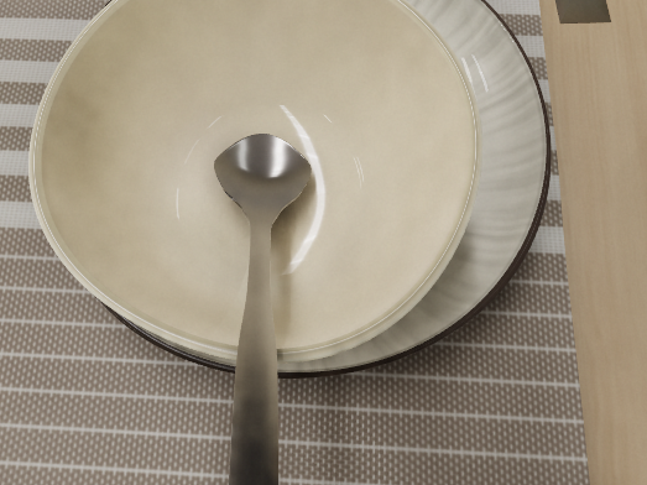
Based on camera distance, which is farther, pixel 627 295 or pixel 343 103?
pixel 627 295

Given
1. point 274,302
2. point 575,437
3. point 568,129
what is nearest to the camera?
point 274,302

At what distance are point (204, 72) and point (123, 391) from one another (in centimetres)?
12.0

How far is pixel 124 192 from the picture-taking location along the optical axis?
17.5 centimetres

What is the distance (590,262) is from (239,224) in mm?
139

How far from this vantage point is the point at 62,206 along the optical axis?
0.143 metres

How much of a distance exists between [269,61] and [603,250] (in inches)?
5.90

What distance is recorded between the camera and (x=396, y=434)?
0.195 meters

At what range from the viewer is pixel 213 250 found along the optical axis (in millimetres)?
188

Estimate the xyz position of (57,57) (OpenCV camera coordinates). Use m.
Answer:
(-0.119, -0.083, 0.233)

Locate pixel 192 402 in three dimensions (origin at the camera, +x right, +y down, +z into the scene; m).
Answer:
(-0.048, 0.059, 0.194)

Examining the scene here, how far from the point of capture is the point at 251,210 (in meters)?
0.175

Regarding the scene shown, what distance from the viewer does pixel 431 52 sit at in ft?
0.514

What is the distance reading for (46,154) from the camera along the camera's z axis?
0.464 feet

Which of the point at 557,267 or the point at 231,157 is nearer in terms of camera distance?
the point at 231,157

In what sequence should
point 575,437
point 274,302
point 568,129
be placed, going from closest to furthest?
point 274,302 → point 575,437 → point 568,129

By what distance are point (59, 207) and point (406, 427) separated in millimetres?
138

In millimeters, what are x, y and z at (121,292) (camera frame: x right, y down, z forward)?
(-54, 13, 139)

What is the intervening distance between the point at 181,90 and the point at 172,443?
126mm

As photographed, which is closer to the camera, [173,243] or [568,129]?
[173,243]

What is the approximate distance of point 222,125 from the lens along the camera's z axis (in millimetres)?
199

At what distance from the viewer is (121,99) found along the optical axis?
0.559 ft

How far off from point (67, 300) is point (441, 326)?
139mm
